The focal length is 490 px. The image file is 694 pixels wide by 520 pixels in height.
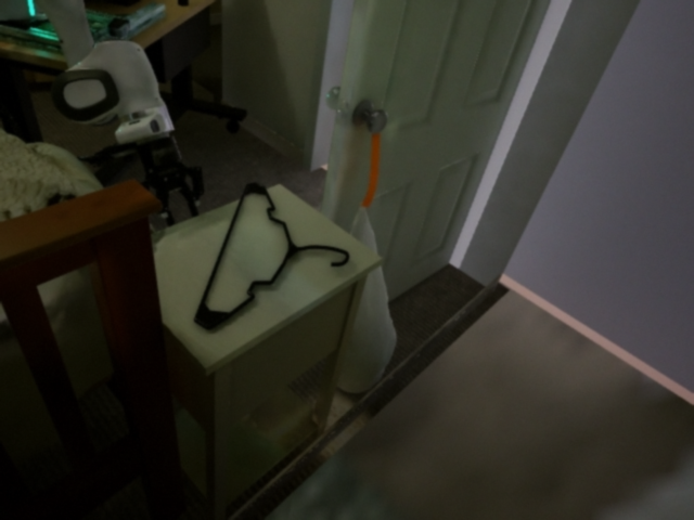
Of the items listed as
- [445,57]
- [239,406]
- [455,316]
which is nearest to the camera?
[239,406]

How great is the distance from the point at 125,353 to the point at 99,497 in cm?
35.7

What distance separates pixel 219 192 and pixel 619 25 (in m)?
1.576

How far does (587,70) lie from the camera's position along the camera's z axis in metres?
1.429

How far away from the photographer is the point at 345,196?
48.11 inches

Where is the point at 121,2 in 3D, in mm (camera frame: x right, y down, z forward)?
(-694, -795, 1524)

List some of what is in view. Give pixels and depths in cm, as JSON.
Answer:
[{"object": "black clothes hanger", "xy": [202, 314], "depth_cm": 76.3}]

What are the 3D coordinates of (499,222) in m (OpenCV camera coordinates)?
(0.565, -0.139, 1.833)

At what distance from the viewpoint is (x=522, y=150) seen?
5.440 ft

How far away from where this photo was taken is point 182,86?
2.313 m

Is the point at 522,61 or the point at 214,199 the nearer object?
the point at 522,61

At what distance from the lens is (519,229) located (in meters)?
1.786

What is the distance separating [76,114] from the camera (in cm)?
87.2

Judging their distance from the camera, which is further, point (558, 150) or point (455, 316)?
point (455, 316)

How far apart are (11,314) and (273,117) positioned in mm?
2043

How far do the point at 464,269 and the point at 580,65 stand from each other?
0.873 metres

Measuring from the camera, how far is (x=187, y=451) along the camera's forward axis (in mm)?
1187

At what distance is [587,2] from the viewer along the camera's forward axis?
53.51 inches
